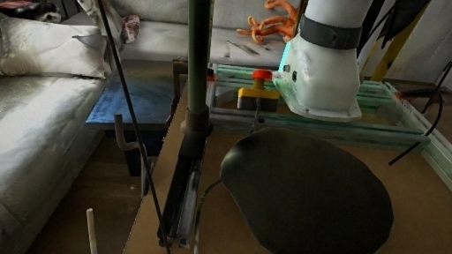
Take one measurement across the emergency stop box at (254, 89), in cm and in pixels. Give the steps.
Real size: about 7.8 cm
Edges: (241, 88), (279, 91)
Size in the image = sqrt((279 - 241)^2 + (91 - 88)^2) = 38 px
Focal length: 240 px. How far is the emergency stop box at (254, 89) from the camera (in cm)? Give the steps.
Depth = focal length * real size / size in the image = 240 * 7.8 / 38 = 49.3 cm
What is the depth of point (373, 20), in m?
1.096
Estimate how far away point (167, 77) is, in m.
1.269
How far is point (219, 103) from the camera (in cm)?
53.7
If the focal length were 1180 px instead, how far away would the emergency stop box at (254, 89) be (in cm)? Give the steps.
Depth = focal length * real size / size in the image = 1180 * 7.8 / 38 = 242.2 cm
